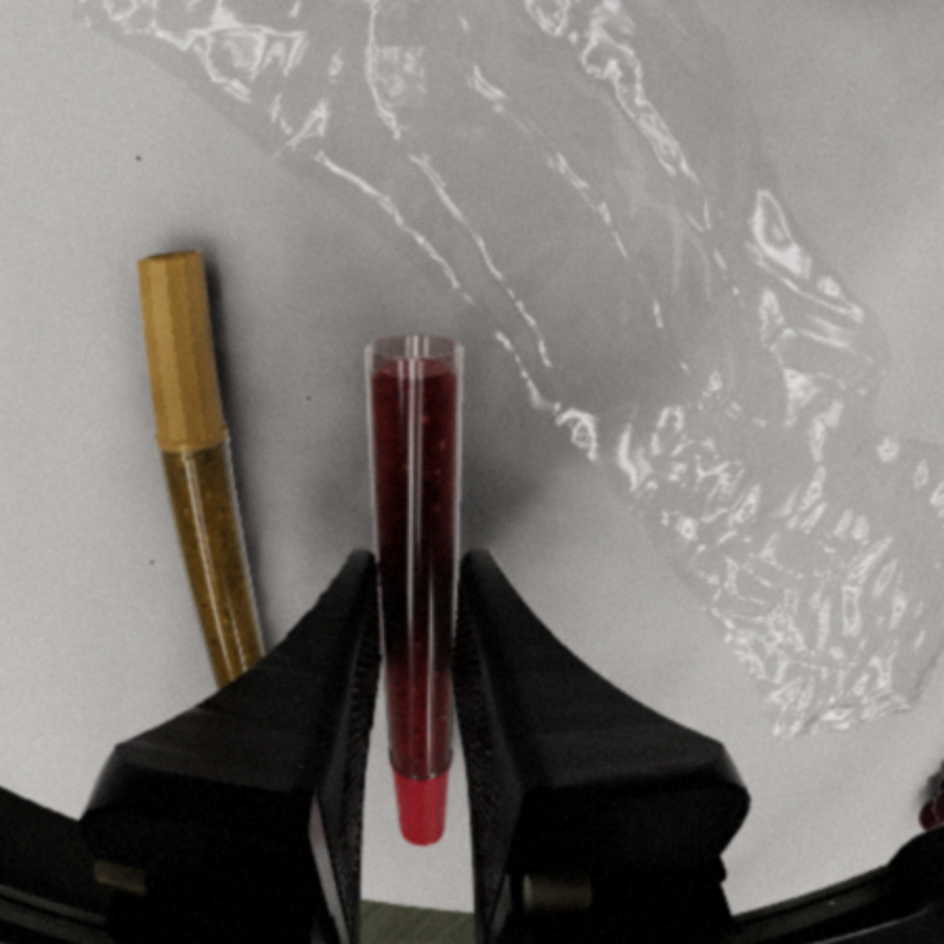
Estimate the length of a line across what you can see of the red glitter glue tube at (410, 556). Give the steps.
Real span ≈ 1.4 cm
Opposite edges: (375, 556), (457, 556)
Span in the image = 457 - 375 = 82 px
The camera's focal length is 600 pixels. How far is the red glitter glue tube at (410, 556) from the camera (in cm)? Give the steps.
Depth = focal length × real span / span in the image = 600 × 1.4 / 82 = 10.2 cm
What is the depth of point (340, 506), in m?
0.13
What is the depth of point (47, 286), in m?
0.11
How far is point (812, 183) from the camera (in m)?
0.10
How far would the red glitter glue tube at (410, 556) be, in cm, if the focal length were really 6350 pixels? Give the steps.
Depth = focal length × real span / span in the image = 6350 × 1.4 / 82 = 108.4 cm
